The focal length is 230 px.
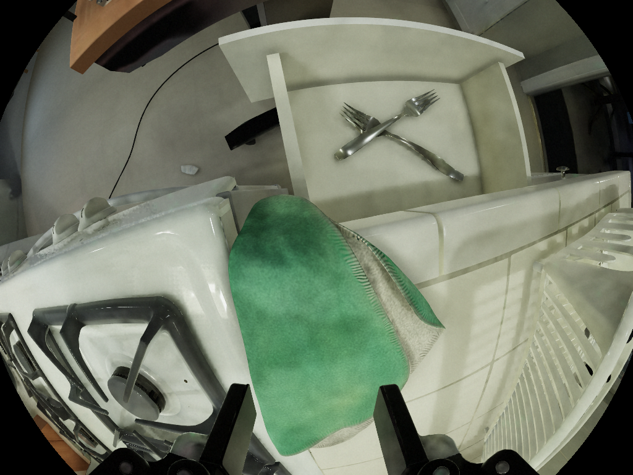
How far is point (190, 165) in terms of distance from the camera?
37.21 inches

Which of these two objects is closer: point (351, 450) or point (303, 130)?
point (351, 450)

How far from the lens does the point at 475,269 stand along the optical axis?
0.133 meters

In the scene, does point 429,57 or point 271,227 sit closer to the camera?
point 271,227

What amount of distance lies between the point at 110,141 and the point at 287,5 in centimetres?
130.2

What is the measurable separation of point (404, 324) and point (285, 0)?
0.456 metres

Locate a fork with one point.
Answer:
(351,148)

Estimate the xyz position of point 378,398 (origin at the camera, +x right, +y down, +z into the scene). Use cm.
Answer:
(2.4, 6.3, 7.3)

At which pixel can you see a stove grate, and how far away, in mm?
(123, 312), 117 mm

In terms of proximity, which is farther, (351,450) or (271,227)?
(351,450)

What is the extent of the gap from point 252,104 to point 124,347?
105.4 centimetres

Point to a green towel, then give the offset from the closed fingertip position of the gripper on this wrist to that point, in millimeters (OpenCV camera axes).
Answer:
[361,330], offset (27, -12, 44)

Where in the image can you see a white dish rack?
(576, 278)

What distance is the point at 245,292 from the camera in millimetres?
109

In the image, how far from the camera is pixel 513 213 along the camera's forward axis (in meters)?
0.126

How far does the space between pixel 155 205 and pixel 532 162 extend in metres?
1.936

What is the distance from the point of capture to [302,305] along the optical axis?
0.115m

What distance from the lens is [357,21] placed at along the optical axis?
0.144 meters

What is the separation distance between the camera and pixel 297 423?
0.128 meters

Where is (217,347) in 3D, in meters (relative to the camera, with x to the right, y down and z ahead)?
(-0.067, 0.075, 0.136)

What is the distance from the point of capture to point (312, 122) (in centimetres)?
27.4

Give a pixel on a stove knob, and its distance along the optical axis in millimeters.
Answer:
(68,227), 166 millimeters
